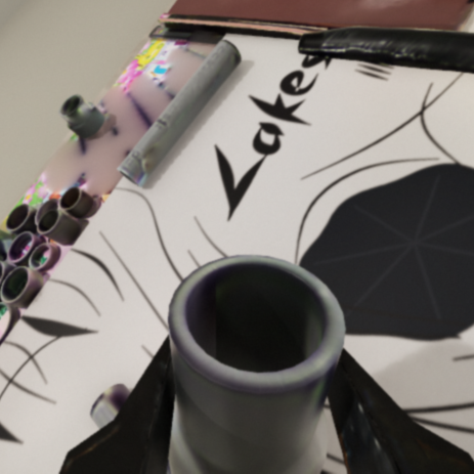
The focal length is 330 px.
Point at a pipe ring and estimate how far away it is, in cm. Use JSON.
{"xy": [77, 208], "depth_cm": 24.3}
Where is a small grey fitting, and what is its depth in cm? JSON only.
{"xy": [83, 114], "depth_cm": 28.1}
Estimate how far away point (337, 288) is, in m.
0.15
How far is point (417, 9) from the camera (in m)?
0.20
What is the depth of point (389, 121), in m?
0.18
